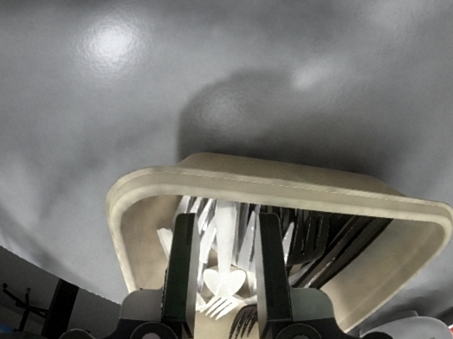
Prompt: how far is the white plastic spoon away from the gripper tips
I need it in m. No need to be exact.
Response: Approximately 0.13 m

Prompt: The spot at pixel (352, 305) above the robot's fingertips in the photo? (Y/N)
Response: N

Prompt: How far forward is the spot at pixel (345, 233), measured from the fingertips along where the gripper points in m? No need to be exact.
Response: Approximately 0.02 m

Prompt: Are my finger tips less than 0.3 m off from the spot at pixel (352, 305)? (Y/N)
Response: Y

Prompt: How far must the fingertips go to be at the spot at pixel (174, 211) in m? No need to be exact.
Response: Approximately 0.05 m

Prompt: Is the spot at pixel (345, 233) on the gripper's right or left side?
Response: Right

